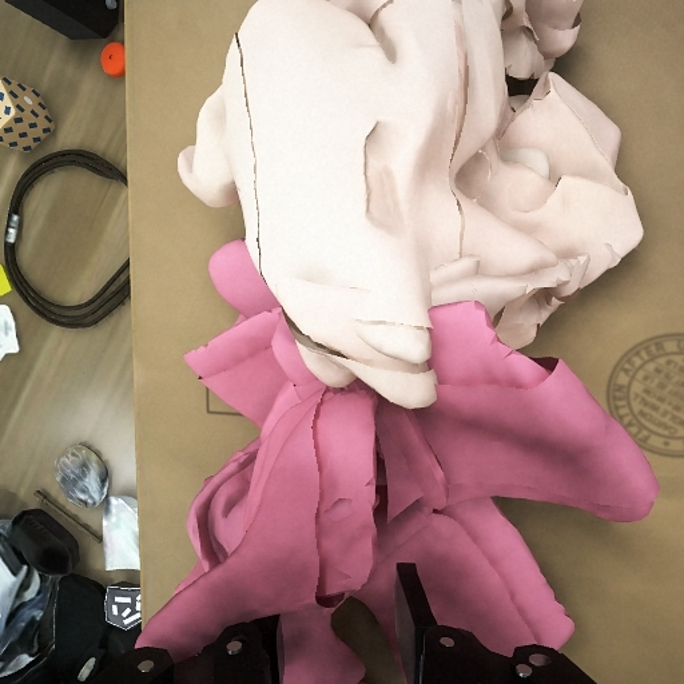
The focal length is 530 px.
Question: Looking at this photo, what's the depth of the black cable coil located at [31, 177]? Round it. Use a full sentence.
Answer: The black cable coil located at [31, 177] sits 65 cm from the camera.

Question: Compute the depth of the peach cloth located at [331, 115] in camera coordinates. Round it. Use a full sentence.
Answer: The z-distance from the camera to the peach cloth located at [331, 115] is 15 cm.

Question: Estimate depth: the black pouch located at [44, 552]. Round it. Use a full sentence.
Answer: The z-distance from the camera to the black pouch located at [44, 552] is 65 cm.

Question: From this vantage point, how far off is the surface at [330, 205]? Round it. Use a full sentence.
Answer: The image puts the surface at [330, 205] at a depth of 14 cm.

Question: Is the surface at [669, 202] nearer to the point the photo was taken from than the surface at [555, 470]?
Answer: no

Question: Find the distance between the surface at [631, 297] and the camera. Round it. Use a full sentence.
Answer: The surface at [631, 297] is at a depth of 22 cm.

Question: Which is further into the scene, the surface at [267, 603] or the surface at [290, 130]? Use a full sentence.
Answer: Between the surface at [267, 603] and the surface at [290, 130], the more distant from the lens is the surface at [290, 130].

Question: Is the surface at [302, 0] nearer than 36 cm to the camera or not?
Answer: yes

